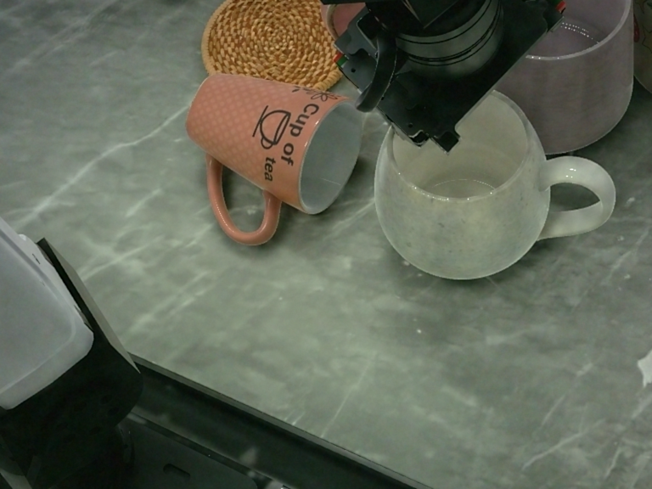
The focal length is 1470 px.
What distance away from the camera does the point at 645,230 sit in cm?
83.8

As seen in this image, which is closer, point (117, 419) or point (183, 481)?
point (117, 419)

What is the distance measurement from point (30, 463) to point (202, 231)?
216 mm

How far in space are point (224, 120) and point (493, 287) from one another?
0.181m

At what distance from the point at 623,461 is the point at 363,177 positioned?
22.9 cm

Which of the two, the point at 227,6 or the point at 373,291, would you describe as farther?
the point at 227,6

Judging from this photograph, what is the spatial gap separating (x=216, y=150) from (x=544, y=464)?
0.259 metres

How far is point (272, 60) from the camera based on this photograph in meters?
0.918

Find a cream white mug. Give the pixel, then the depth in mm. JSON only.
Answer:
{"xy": [430, 222], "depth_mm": 769}

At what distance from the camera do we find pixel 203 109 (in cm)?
85.2

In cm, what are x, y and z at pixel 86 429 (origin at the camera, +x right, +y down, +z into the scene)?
(-11.0, 8.5, 67.2)

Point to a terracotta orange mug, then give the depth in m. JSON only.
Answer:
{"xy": [269, 121], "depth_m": 0.826}

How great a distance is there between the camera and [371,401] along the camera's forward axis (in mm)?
800

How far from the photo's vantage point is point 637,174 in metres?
0.857

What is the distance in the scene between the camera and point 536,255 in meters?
0.836

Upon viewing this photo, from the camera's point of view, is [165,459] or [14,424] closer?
[14,424]

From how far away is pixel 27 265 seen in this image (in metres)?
0.600

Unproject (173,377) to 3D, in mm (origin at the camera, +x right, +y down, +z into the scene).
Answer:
(-86, 75, 828)

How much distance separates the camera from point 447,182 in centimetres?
85.6
